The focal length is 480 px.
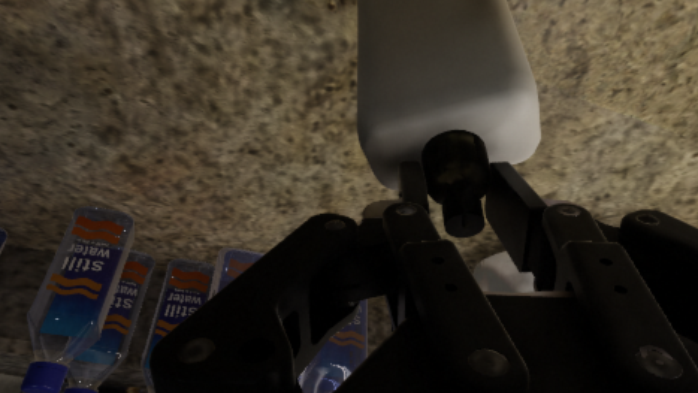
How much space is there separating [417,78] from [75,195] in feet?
1.531

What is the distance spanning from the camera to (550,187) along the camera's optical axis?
0.482m

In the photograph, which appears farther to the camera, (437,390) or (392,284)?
(392,284)

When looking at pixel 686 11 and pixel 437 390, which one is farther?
pixel 686 11

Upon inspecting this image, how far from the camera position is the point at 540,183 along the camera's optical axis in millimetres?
476

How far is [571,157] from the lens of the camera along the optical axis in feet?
1.452

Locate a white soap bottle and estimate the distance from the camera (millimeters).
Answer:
[444,62], 166 millimeters

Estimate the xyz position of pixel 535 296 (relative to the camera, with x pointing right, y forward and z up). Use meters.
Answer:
(0.039, 0.099, -0.020)

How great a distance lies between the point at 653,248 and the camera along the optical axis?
0.372 feet

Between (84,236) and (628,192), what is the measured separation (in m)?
0.563

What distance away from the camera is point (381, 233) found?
0.127 m

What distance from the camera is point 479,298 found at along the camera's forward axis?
0.086 meters

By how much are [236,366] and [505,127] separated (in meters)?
0.117

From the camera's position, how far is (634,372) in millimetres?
71

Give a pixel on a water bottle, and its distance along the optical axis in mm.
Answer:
(76, 277), 479 mm

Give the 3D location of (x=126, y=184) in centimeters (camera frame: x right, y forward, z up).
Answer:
(-22.6, 49.5, 1.4)

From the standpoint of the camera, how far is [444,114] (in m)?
0.156

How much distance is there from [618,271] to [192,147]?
40.8 centimetres

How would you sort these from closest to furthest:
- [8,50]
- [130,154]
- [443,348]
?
[443,348] < [8,50] < [130,154]
